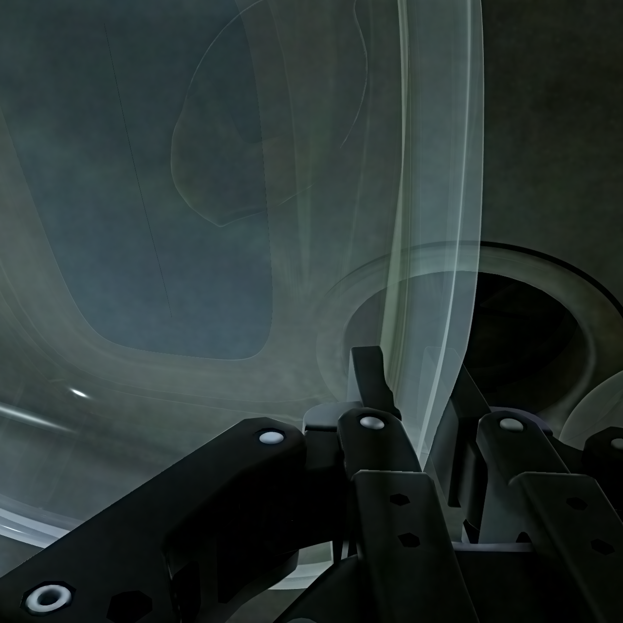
Prompt: pixel (585, 186) further than 40 centimetres from cam
A: No
B: Yes
Response: A

Prompt: Measure the straight-line distance from pixel (549, 410) to pixel (176, 497).
A: 11 centimetres
B: 20 centimetres
Response: B

Prompt: the depth at pixel (468, 582)?
A: 15 centimetres
B: 41 centimetres
C: 25 centimetres
D: 9 centimetres
Response: D

Prompt: Q: distance between pixel (168, 515) and pixel (468, 582)?
A: 1 centimetre
B: 2 centimetres
C: 4 centimetres
D: 3 centimetres
Response: C

